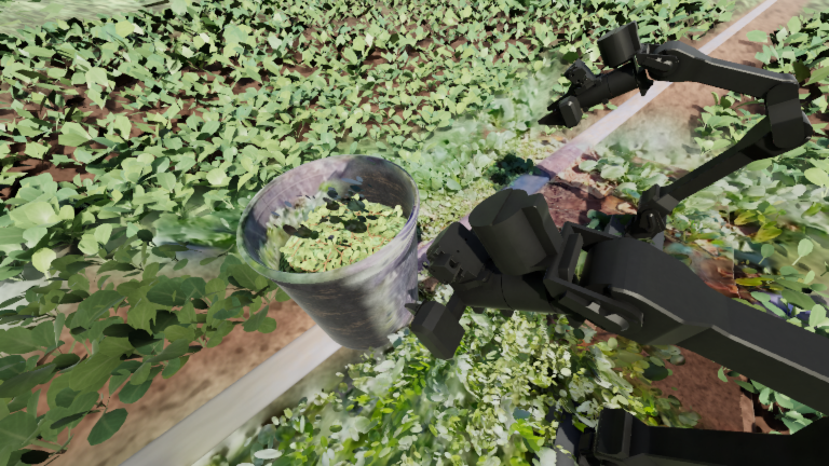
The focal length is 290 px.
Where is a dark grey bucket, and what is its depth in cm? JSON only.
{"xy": [322, 259], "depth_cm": 55.0}
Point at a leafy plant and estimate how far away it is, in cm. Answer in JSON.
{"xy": [501, 436], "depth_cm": 52.3}
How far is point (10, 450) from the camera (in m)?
0.55
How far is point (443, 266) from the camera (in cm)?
29.1
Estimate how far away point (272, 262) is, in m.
0.60
